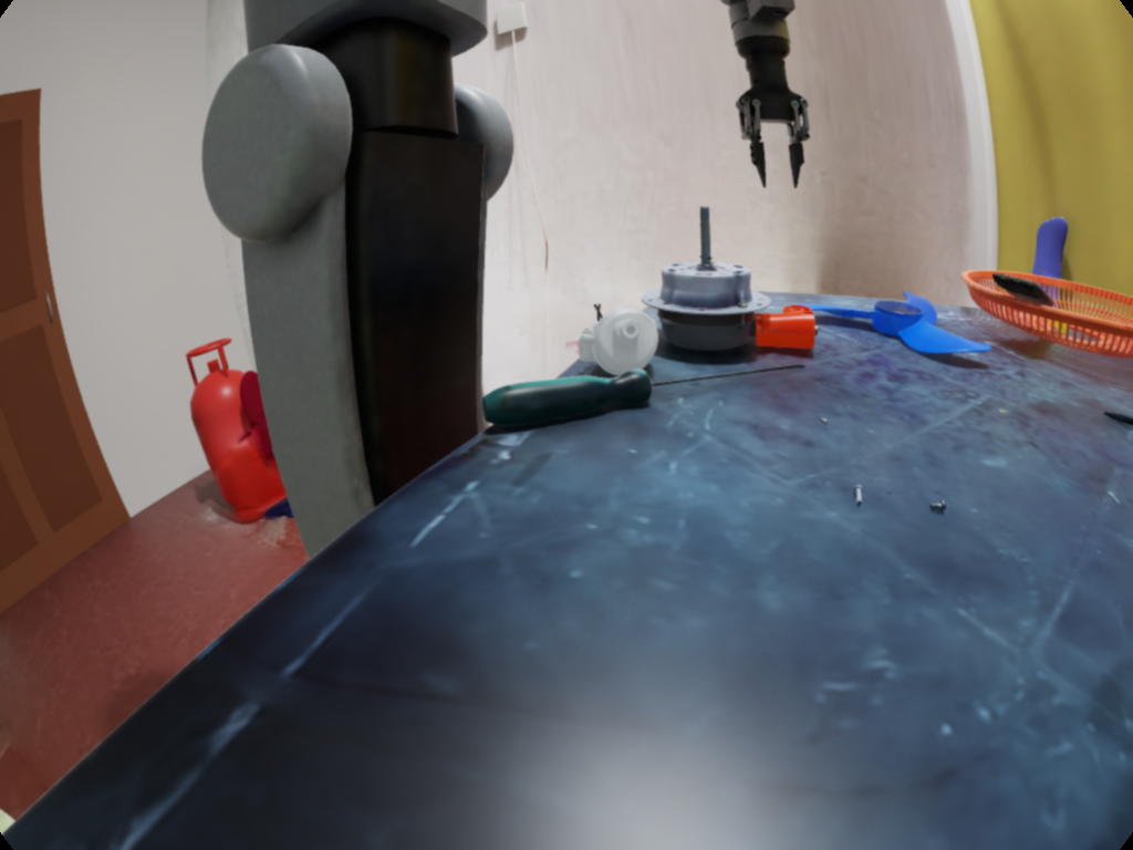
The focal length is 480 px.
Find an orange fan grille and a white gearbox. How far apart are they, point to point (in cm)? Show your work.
Orange fan grille: at (1038, 327), depth: about 28.2 cm
White gearbox: at (620, 342), depth: about 27.8 cm
Difference across the image: about 40.3 cm
Depth difference = 28.2 - 27.8 = 0.4 cm
Straight-line distance = sqrt(difference across the image^2 + depth difference^2) = sqrt(40.3^2 + 0.4^2) = 40.3 cm
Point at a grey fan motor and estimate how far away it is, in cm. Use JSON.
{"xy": [714, 318], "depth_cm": 31.3}
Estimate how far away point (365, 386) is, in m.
0.342
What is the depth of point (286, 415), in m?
0.360
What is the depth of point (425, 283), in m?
0.364
